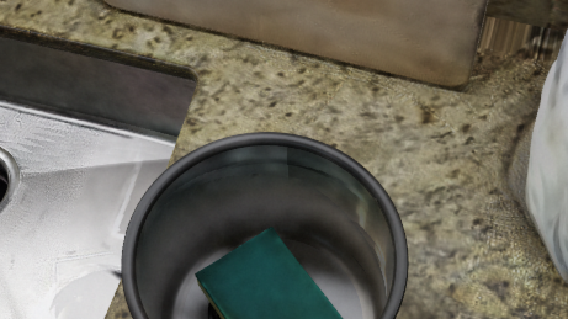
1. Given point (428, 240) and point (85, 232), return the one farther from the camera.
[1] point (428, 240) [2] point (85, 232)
2
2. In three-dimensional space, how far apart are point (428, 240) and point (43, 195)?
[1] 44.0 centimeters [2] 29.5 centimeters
1
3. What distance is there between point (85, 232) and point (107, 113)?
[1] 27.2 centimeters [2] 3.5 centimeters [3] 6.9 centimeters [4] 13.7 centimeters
4
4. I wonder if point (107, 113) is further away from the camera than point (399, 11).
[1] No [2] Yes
2
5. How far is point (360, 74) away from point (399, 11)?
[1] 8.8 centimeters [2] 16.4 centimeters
1
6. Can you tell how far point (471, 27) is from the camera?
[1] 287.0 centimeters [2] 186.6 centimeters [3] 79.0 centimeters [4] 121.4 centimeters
3
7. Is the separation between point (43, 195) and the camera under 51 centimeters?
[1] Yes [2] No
2
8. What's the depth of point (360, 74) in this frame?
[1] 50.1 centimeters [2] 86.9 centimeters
2
